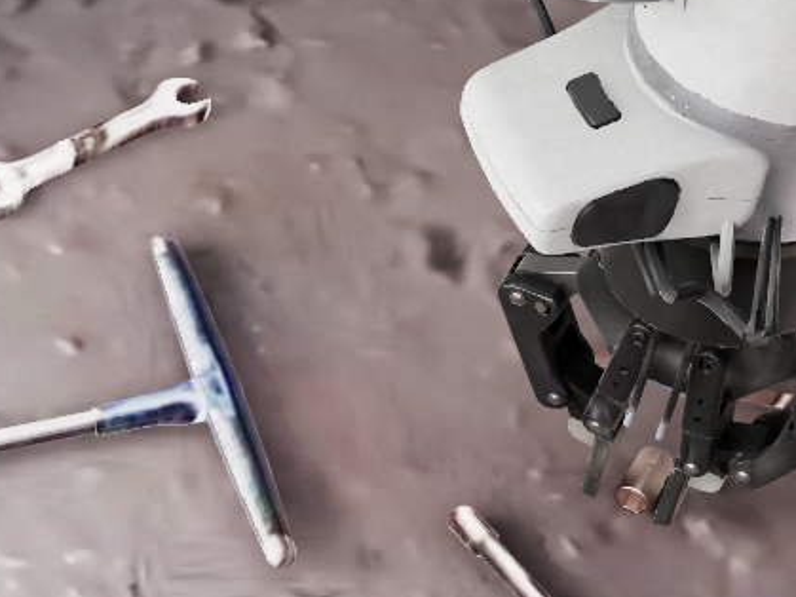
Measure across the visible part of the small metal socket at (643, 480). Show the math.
Actual size ≈ 2.8 cm
Endpoints: (626, 509), (662, 449)
Apparent size = √((662 − 626)² + (509 − 449)²) = 70 px
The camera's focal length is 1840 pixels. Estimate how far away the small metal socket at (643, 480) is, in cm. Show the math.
Depth = focal length × actual size ÷ apparent size = 1840 × 2.8 ÷ 70 = 73.6 cm
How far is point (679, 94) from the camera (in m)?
0.525
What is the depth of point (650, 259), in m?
0.551
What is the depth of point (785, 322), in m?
0.593
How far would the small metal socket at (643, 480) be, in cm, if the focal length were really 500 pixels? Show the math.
Depth = focal length × actual size ÷ apparent size = 500 × 2.8 ÷ 70 = 20.0 cm
